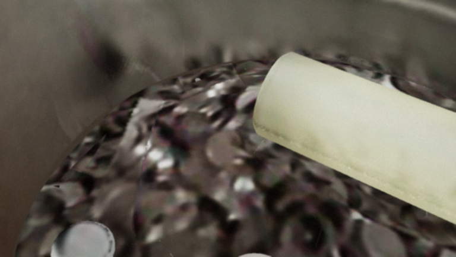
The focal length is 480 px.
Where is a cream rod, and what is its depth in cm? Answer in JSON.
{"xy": [424, 164], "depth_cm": 14.7}
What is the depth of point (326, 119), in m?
0.158
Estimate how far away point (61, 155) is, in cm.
18.7
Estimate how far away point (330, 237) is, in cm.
15.8
